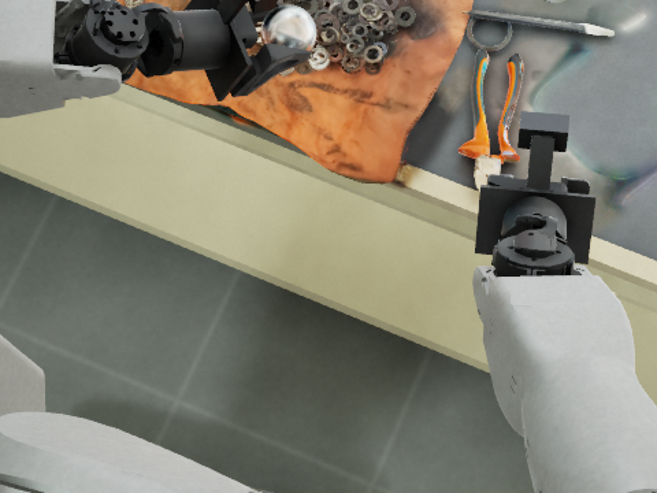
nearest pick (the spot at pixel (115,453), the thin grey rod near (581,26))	the spot at pixel (115,453)
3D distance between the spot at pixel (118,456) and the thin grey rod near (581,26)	0.82 m
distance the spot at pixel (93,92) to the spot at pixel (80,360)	1.31 m
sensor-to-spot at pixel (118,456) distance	0.99 m
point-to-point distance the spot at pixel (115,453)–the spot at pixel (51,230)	1.79 m
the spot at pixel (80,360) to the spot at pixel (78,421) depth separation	1.62 m
